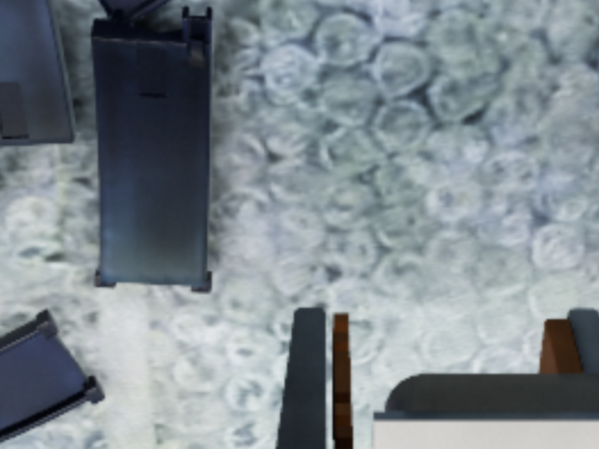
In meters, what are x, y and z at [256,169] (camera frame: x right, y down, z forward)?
(-0.008, -0.010, 0.240)

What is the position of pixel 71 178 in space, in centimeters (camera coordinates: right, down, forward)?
(-4.1, -0.8, 24.1)

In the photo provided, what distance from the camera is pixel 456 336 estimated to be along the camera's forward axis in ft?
0.849

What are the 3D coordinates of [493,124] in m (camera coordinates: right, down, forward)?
(0.034, -0.018, 0.235)

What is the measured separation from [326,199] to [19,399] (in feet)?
0.241

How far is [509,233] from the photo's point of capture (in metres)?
0.247

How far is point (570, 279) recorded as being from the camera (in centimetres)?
25.2

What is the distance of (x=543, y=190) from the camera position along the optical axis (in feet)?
0.793

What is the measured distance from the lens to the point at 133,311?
25.6 centimetres

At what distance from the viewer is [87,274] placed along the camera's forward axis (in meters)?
0.252

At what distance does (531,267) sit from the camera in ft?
0.822

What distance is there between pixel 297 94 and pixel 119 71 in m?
0.031

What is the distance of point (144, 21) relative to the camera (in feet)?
0.739

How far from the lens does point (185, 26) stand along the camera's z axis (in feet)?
0.700
